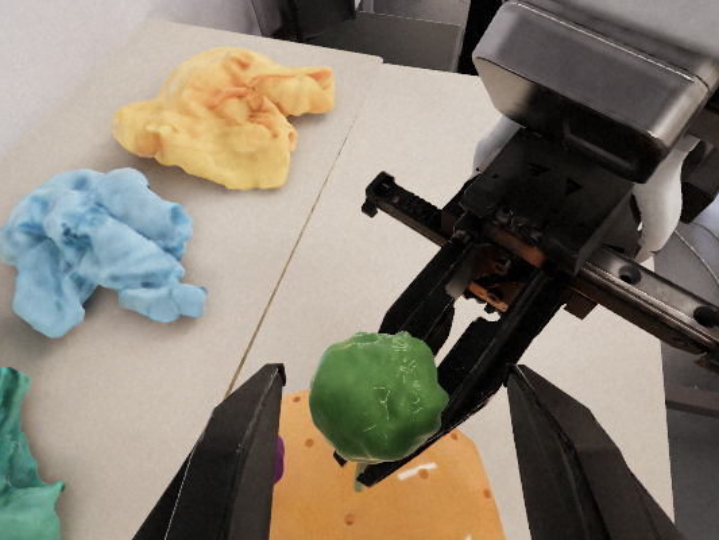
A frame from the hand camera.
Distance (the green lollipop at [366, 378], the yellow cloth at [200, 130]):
23.2 inches
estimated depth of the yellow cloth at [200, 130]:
24.1 inches
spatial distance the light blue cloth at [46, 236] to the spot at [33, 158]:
8.1 inches
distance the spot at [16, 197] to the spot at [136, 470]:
15.8 inches
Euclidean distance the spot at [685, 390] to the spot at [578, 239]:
51.6 inches
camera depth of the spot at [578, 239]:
4.9 inches
